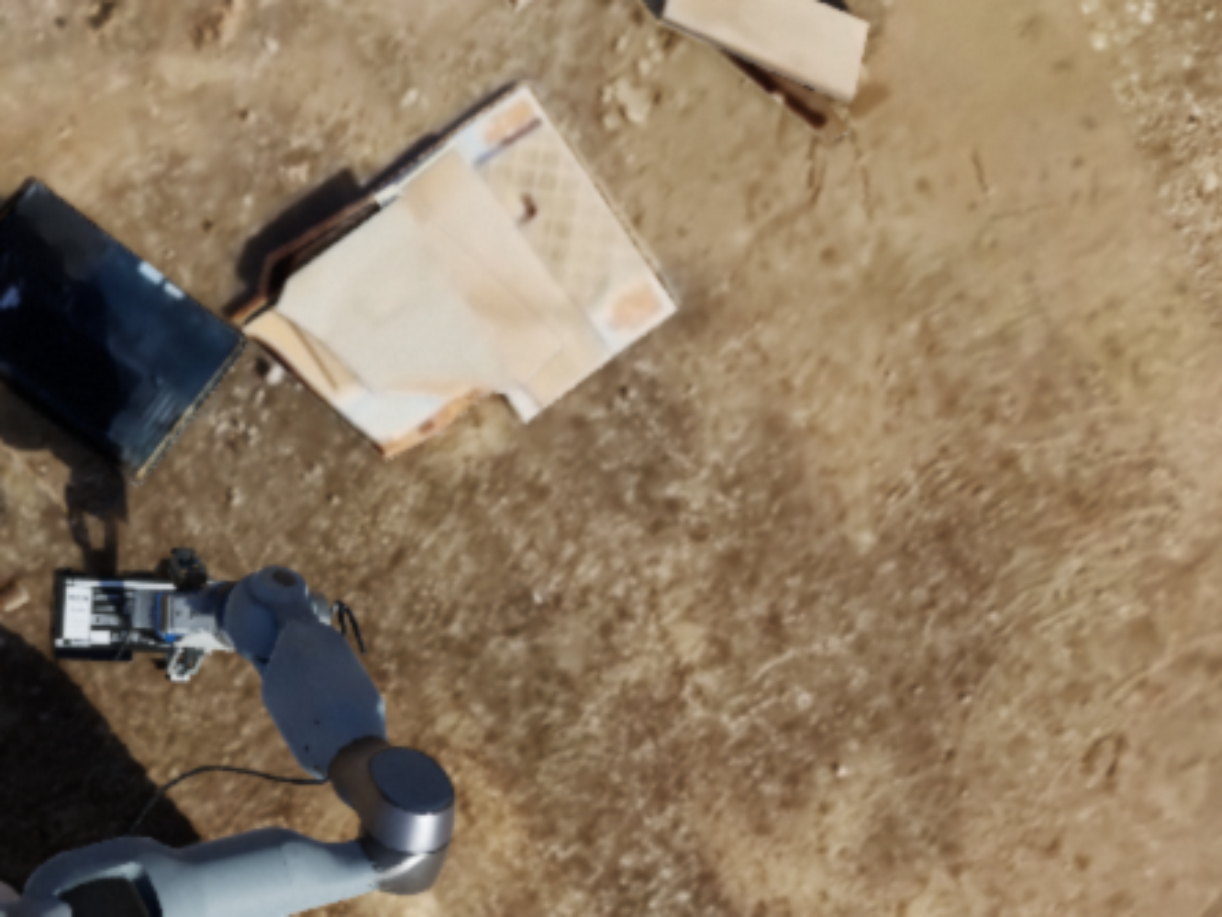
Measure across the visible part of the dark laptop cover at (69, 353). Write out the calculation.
Actual span ~ 21.0 cm
Opposite edges: (30, 405), (141, 259)
Span in pixels = sqrt((141 - 30)**2 + (405 - 259)**2) = 183 px
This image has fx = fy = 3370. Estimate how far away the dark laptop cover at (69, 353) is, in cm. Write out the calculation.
Depth = focal length * actual span / span in pixels = 3370 * 21.0 / 183 = 386.7 cm
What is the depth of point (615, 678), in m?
3.90
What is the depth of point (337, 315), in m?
3.89
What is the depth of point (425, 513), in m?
3.90
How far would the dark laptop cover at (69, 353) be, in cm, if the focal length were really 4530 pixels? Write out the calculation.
Depth = focal length * actual span / span in pixels = 4530 * 21.0 / 183 = 519.8 cm
